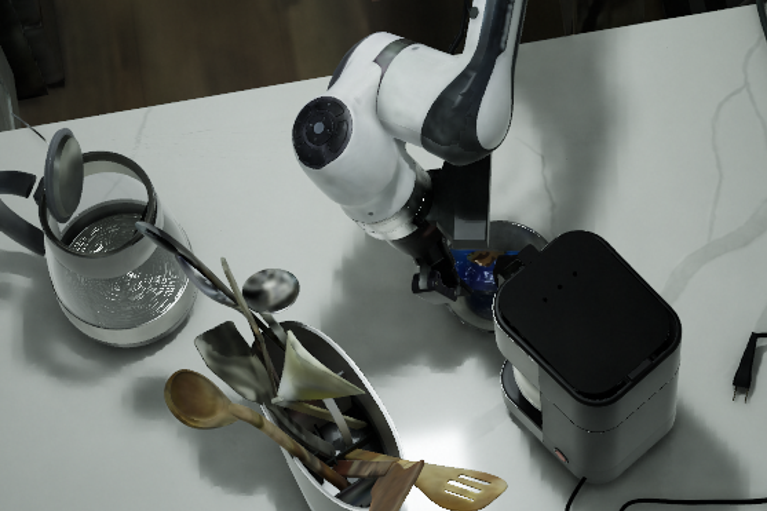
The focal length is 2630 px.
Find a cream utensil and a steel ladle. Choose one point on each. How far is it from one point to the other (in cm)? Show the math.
Cream utensil: pixel (291, 390), depth ~ 270.0 cm
Steel ladle: pixel (271, 283), depth ~ 269.7 cm
Difference across the image ~ 11.2 cm
Depth difference = 270.0 - 269.7 = 0.3 cm
Distance = sqrt(difference across the image**2 + depth difference**2) = sqrt(11.2**2 + 0.3**2) = 11.2 cm
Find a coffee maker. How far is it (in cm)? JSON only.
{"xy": [632, 389], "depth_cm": 257.9}
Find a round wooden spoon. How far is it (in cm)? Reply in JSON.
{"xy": [187, 393], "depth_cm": 258.6}
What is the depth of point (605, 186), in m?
2.924
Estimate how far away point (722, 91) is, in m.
2.959
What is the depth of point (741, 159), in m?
2.928
